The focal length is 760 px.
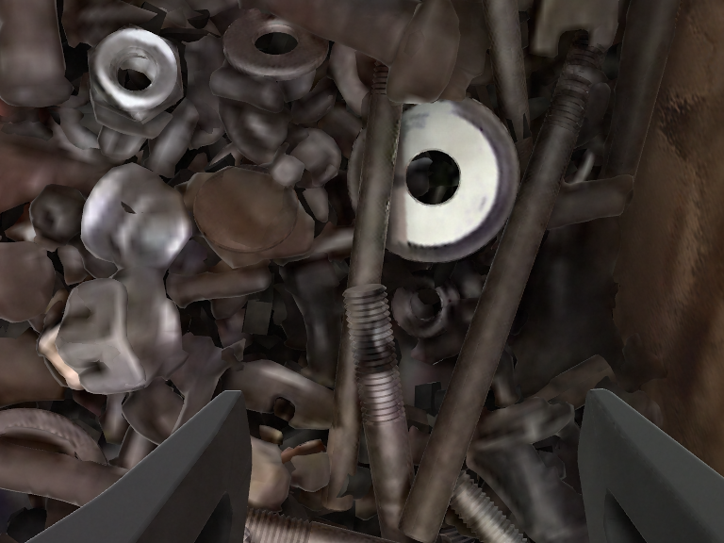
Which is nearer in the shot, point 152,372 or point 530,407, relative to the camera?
point 152,372

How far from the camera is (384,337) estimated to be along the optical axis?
16.3cm

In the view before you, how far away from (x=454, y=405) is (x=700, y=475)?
0.285ft

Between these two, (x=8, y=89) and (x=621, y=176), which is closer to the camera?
(x=8, y=89)

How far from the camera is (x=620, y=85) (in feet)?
0.57

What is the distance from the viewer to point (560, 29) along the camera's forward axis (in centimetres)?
17.3

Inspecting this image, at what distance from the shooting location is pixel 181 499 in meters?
0.08

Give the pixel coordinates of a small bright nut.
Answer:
(138, 110)

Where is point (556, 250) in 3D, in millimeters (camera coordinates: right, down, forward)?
(53, -6, 204)

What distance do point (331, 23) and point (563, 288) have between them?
94mm

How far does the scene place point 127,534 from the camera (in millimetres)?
71

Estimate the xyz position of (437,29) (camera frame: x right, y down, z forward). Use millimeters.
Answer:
(15, -47, 148)

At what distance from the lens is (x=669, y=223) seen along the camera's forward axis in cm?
17.7

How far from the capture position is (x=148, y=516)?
7.4 centimetres

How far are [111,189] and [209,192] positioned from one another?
19 mm

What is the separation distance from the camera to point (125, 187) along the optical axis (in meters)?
0.15

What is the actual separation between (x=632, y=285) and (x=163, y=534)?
15.8cm

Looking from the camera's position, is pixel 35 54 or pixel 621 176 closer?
pixel 35 54
